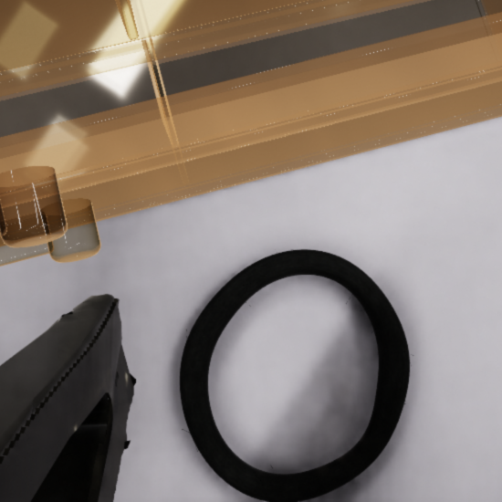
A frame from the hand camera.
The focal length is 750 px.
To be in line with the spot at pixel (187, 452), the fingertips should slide 2.4cm left.
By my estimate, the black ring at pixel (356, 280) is 14.8cm from the camera.
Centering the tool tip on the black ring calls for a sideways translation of 0.9cm right.
